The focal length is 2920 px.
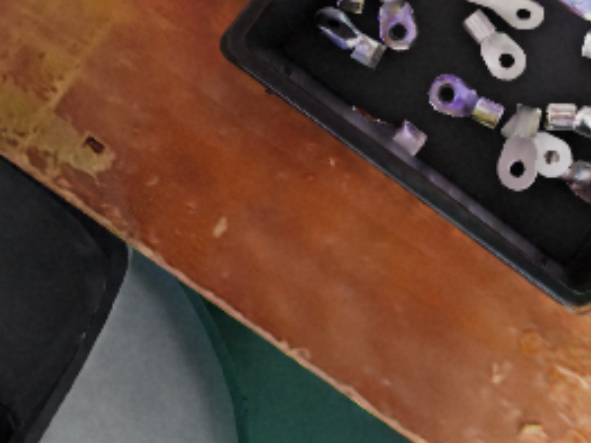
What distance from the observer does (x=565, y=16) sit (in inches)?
64.04

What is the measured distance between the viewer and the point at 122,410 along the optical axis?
78.26 inches

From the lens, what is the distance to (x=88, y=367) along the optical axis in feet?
6.53

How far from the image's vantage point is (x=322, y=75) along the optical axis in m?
1.63

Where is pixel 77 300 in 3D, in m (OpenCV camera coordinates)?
(-0.156, 0.056, 2.104)

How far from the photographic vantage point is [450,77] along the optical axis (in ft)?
5.33

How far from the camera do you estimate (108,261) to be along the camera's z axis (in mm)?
2057

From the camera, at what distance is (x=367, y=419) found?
91.75 inches

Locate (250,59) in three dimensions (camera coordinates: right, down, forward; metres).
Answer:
(-0.024, -0.087, 1.570)

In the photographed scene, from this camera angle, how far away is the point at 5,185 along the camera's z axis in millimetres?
2109

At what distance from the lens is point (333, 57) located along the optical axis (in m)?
1.63
